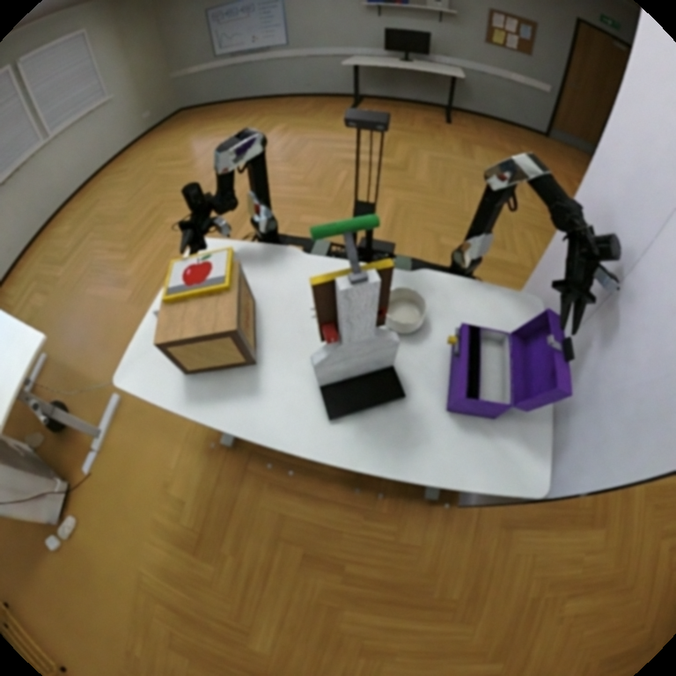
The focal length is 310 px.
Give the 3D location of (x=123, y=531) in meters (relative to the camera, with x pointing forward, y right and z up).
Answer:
(1.078, -1.079, -0.972)

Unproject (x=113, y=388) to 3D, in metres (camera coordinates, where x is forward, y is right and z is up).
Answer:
(1.484, -1.334, -0.300)

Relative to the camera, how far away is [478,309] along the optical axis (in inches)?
31.59

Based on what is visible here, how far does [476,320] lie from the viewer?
2.570ft

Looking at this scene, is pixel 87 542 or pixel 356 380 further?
pixel 87 542

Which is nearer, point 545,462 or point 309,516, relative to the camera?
point 545,462

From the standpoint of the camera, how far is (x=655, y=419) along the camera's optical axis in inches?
11.46

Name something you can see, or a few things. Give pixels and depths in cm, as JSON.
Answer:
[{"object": "stand", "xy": [370, 363], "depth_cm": 66.2}, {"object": "crate", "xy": [216, 343], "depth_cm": 63.2}, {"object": "case", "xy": [533, 344], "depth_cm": 61.8}]

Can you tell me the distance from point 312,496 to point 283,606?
537 millimetres

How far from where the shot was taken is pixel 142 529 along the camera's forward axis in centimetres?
109.5

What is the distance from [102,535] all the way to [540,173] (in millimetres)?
2222

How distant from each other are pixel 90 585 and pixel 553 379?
219.0 centimetres

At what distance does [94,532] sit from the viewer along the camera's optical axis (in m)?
1.049

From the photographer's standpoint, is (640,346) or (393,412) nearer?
(640,346)

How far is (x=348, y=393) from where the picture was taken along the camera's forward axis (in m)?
0.680

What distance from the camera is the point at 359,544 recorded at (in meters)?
1.093

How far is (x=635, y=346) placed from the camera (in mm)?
381

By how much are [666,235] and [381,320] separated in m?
0.590
